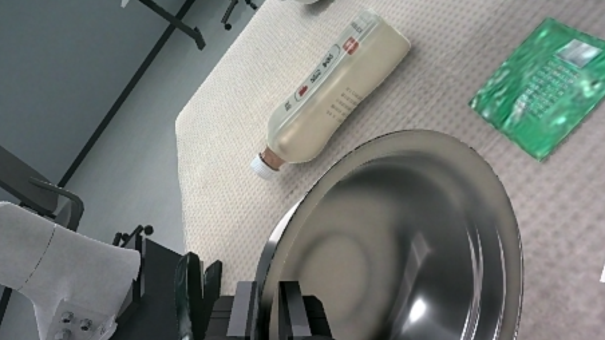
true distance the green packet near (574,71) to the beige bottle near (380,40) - 199 mm.
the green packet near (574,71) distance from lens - 373 mm.
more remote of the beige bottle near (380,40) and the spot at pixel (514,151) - The beige bottle near (380,40).
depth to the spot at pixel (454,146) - 201 mm.
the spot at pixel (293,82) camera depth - 741 mm.
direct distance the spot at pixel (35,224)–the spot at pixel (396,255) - 671 mm.
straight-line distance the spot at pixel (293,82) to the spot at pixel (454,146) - 556 mm.
